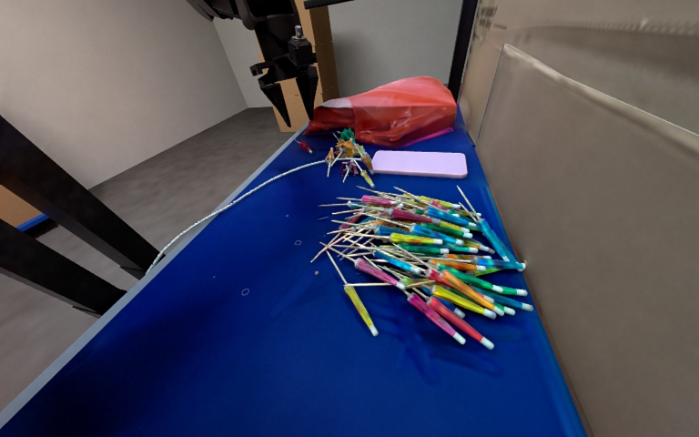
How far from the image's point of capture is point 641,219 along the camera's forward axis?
0.10 m

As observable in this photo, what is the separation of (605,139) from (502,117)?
17.5 cm

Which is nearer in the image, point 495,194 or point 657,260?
point 657,260

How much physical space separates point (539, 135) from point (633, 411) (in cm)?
18.9

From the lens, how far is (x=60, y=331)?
103.1 centimetres

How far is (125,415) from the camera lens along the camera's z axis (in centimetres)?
15.4

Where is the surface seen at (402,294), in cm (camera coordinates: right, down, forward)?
(5.0, 7.2, 19.7)

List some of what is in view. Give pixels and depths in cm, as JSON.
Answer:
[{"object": "yellow pick", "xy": [349, 289], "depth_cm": 19.8}, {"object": "red plastic bag", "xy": [392, 116], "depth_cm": 44.5}, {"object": "pink pick", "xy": [360, 264], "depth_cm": 20.1}]

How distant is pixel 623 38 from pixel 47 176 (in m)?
0.67

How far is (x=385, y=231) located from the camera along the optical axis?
0.735 ft

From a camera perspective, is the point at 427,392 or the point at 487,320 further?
the point at 487,320

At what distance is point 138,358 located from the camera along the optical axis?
0.600 feet

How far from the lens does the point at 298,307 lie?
0.20 m

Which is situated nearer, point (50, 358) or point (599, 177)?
point (599, 177)

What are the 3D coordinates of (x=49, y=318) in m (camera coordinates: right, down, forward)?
(-1.578, 0.525, 1.096)

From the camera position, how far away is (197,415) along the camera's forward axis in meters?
0.15

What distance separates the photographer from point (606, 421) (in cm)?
11.0

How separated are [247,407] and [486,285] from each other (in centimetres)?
20.6
